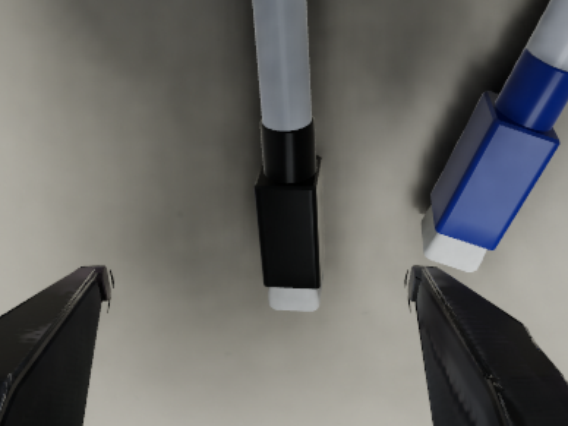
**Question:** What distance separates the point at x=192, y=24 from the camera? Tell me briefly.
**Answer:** 11.2 centimetres or so.

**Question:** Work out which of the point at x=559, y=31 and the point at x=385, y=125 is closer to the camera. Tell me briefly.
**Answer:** Looks like the point at x=559, y=31.

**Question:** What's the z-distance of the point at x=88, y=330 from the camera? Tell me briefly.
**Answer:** 8.7 centimetres.

